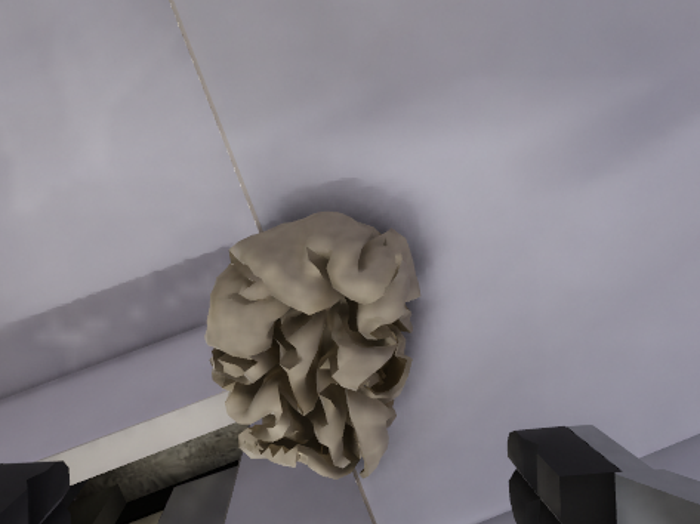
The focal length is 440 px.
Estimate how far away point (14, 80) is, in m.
0.30
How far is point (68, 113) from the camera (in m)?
0.31
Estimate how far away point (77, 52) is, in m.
0.30
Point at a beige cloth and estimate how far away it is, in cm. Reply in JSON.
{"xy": [289, 358], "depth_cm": 13.1}
